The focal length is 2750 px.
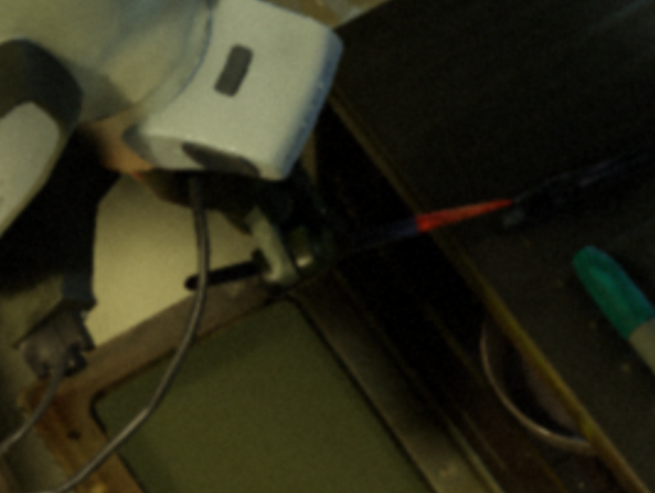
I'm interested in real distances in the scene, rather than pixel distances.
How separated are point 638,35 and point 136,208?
384mm

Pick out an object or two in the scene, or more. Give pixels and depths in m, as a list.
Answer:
- dark pen (621, 163): 1.372 m

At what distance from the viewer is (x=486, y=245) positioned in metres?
1.362

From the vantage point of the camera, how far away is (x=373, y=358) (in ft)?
5.041

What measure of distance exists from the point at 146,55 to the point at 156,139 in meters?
0.038

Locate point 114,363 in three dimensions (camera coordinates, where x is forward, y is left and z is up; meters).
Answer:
(1.544, 0.120, -0.066)

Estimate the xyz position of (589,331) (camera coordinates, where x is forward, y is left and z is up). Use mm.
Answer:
(1334, -127, -41)

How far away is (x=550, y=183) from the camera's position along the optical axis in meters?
1.380

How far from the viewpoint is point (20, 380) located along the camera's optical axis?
161.7 centimetres

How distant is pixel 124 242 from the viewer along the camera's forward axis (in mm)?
1667

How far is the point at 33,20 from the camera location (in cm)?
103.1

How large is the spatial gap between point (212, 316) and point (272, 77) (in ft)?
1.557

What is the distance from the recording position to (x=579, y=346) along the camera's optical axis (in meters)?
1.330

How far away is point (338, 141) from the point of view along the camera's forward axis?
1495 millimetres
